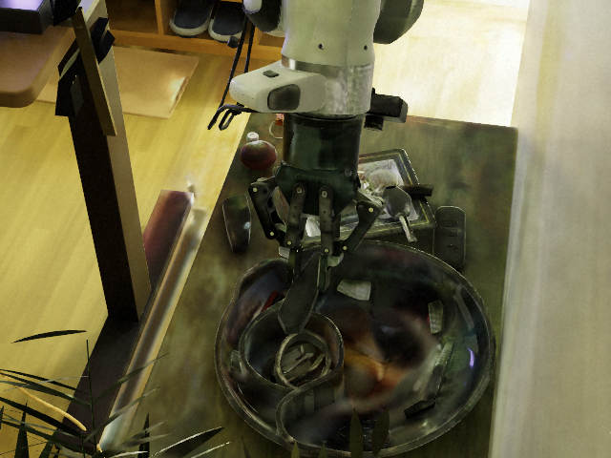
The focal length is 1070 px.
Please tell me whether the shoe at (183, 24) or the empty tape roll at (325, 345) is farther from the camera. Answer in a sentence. I'd go with the shoe.
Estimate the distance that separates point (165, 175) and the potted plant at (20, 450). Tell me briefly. Around 1929 mm, point to point.
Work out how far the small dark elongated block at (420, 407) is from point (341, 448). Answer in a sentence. My estimate is 91 mm.
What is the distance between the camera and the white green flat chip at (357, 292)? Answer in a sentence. Its depth is about 1151 mm.
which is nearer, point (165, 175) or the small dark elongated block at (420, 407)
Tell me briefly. Closer: the small dark elongated block at (420, 407)
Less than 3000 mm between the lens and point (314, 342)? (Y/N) Y
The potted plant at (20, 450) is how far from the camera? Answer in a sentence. It's 549 mm away.
